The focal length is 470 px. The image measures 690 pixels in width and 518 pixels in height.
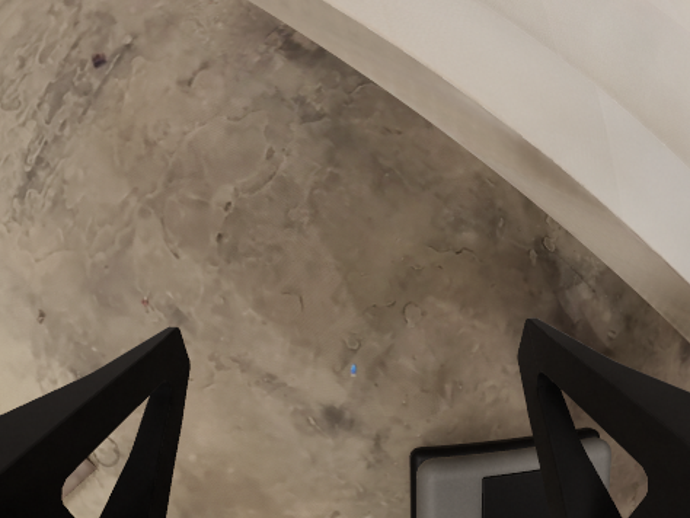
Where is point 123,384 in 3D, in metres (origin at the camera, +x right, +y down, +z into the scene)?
(-0.044, 0.026, 0.085)

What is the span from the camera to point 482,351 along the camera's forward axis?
1.144 metres

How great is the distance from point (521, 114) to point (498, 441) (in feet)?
3.008

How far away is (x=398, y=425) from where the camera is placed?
1.126 m

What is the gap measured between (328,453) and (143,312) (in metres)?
0.610

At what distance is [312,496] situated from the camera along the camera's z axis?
1.106m

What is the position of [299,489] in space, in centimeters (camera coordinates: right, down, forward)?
(-12.0, 59.6, 110.9)

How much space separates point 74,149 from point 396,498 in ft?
4.458

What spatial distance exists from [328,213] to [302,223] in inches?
2.85

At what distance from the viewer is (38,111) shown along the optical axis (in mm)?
1277

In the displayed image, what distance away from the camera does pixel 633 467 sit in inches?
42.55

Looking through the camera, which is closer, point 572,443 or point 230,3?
point 572,443

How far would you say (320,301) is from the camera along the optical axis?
3.847 feet

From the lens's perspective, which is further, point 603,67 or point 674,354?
point 674,354

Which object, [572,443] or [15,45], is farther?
[15,45]

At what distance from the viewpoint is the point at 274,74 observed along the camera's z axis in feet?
4.135

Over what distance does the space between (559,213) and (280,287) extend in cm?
87.1

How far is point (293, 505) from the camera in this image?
3.621ft

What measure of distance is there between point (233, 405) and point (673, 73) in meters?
1.140

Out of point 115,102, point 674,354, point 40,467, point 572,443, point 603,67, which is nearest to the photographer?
point 40,467

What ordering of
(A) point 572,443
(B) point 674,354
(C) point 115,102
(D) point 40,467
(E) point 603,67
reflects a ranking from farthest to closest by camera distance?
(C) point 115,102, (B) point 674,354, (E) point 603,67, (A) point 572,443, (D) point 40,467

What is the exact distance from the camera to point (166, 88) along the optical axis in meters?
1.267

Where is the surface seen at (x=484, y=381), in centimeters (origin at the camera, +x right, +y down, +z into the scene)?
(35.2, 31.6, 113.3)
